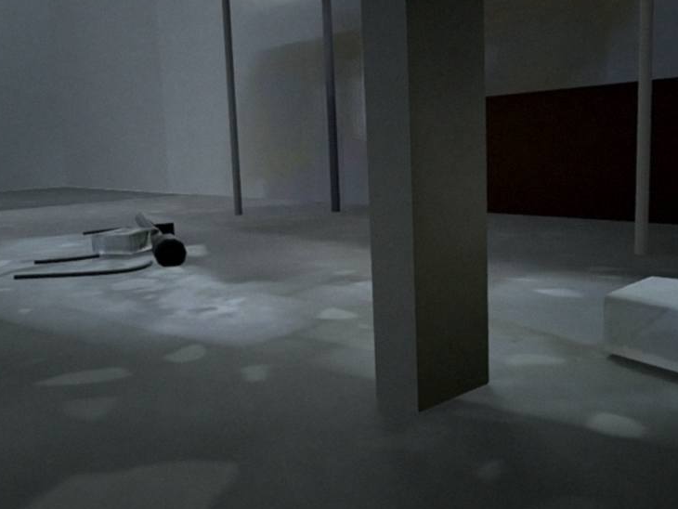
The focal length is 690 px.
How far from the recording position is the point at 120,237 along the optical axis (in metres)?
1.181

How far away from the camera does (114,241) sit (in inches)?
46.67

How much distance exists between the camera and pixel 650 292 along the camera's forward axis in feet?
1.844

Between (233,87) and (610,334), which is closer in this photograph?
(610,334)

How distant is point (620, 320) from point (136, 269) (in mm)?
727

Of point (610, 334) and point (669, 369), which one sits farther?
point (610, 334)

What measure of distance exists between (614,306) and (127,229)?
36.23 inches

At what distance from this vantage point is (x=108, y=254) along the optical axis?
47.23 inches

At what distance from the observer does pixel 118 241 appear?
1183 millimetres

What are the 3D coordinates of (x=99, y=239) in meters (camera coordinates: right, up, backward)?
(-0.413, 0.027, -1.194)

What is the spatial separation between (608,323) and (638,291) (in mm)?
37

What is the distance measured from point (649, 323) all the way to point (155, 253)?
2.498 ft

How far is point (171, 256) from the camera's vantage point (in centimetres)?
108.4

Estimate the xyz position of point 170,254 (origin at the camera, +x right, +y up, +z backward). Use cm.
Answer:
(-26.4, 0.1, -108.3)

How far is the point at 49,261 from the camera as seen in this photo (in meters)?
1.155

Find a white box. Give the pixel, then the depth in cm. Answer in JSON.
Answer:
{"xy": [657, 327], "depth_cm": 52.6}

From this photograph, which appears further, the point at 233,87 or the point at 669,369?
the point at 233,87

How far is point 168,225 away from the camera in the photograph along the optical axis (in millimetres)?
1351
